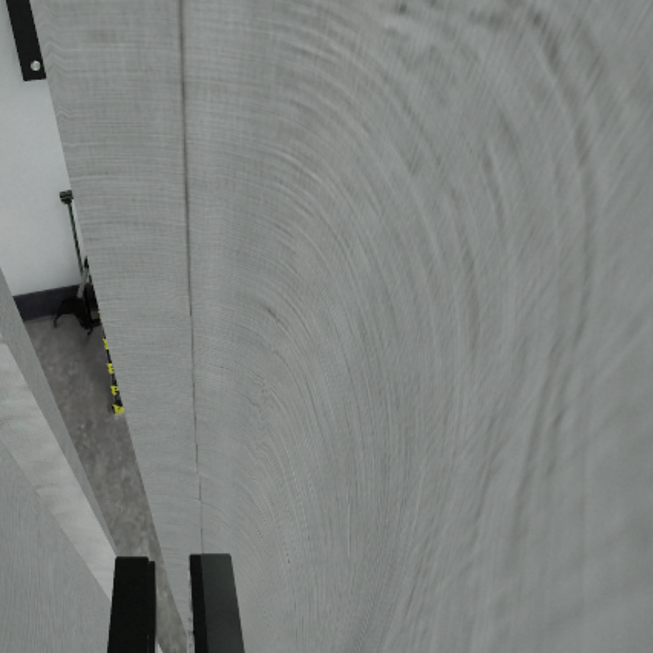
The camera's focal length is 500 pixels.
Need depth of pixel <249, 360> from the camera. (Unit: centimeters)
21 cm

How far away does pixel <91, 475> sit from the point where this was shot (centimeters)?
148 cm

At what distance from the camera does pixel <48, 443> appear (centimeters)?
23 cm

